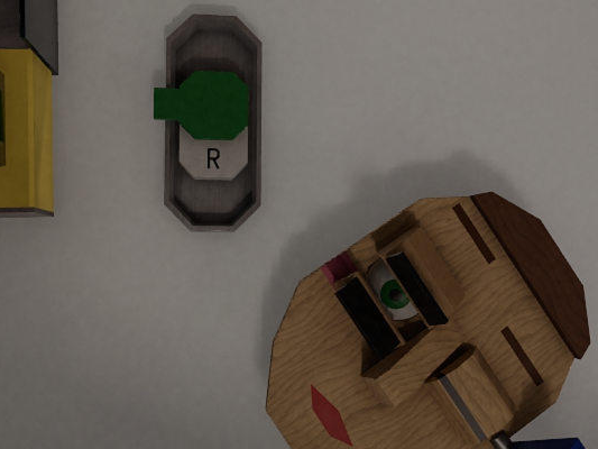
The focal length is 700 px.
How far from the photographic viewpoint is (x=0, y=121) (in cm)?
43.9

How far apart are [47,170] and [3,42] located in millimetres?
82

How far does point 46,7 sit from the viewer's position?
438 millimetres

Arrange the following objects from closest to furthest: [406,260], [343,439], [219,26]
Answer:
1. [406,260]
2. [343,439]
3. [219,26]

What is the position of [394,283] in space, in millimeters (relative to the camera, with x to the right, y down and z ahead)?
(58, 36, 429)

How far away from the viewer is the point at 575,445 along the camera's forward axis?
407 millimetres

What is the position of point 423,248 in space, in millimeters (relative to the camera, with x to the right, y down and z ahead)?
(76, 15, 426)

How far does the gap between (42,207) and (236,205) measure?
121 millimetres

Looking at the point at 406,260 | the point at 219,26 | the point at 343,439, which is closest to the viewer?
the point at 406,260

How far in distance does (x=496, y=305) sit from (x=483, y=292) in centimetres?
1.3

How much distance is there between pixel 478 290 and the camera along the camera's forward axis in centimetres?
45.3

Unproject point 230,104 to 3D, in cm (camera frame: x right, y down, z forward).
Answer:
(-4.4, -7.7, 45.6)

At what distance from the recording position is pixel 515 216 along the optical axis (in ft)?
1.474

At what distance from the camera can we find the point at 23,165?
0.459 m

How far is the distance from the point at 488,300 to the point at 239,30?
24.1 centimetres

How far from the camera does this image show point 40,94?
0.435 m

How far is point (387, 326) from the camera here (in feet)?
1.376

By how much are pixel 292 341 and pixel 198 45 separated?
20.7cm

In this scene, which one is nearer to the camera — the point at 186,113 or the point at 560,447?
the point at 560,447

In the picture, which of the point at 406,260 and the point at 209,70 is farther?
the point at 209,70

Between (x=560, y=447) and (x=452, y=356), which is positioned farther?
(x=452, y=356)

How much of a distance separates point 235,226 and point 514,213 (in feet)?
0.592

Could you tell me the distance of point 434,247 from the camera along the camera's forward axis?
0.450 m
